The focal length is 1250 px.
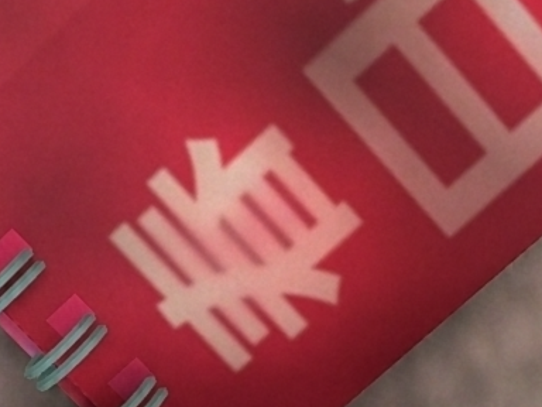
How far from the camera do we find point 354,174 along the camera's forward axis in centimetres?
14.3

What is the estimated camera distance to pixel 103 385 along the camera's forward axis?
0.147m

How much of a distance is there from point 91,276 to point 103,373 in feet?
0.039

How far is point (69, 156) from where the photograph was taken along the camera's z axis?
0.466 ft

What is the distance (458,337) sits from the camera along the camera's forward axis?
160 millimetres

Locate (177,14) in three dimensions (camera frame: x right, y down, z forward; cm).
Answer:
(-1.0, -2.1, 13.9)

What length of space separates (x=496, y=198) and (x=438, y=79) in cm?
1.5

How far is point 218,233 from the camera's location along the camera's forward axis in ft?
0.472

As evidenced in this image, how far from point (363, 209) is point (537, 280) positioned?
0.029m

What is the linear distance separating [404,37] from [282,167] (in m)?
0.020

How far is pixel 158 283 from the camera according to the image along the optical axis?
14.5 cm

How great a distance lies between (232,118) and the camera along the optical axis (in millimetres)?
141

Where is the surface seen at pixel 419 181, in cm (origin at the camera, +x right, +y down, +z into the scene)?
(1.7, -0.2, 14.3)

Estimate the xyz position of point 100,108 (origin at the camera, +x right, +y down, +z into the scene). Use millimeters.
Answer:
(-19, -11, 141)

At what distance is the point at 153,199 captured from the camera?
0.469 ft

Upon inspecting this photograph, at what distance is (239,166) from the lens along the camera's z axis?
0.467 feet
